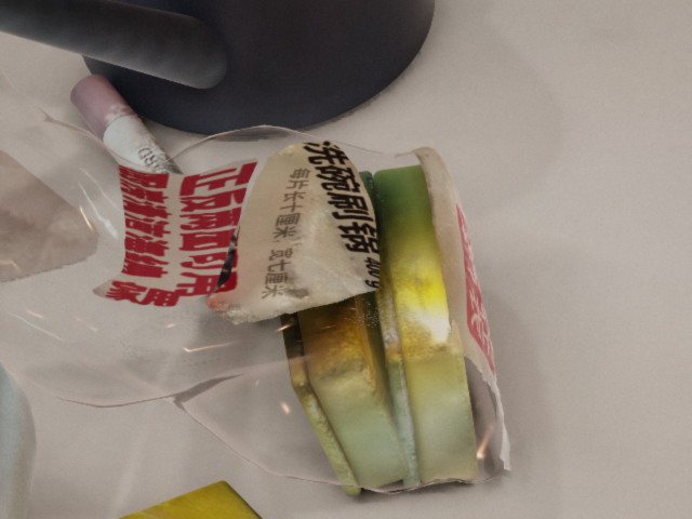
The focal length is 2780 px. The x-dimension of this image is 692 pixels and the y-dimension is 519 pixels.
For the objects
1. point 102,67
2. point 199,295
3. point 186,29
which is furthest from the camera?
point 102,67

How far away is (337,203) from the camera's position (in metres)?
0.940

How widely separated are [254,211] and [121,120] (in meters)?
0.165

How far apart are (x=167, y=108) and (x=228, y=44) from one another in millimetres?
44

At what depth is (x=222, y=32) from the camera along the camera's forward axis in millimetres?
1064

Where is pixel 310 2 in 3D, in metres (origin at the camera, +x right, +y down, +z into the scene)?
(-0.013, -0.098, 1.062)

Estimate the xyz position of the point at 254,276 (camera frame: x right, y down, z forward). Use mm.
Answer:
(-30, 5, 903)

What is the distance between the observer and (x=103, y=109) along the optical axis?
1089 millimetres

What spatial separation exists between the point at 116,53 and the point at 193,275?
0.130 m

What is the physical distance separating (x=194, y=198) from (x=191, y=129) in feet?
0.509

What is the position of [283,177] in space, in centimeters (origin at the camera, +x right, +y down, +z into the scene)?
(-2.1, -2.8, 94.8)

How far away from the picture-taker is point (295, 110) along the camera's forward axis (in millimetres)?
1088

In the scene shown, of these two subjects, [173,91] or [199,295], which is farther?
[173,91]

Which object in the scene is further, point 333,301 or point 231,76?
point 231,76

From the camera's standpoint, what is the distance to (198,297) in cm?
89.5

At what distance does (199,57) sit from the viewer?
1.052 m

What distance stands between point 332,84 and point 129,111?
80 millimetres

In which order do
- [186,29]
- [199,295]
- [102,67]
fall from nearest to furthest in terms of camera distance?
1. [199,295]
2. [186,29]
3. [102,67]

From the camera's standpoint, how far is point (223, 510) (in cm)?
92.4

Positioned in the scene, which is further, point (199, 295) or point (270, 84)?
point (270, 84)

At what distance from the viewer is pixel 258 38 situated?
1.065m

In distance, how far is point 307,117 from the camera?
1091 millimetres
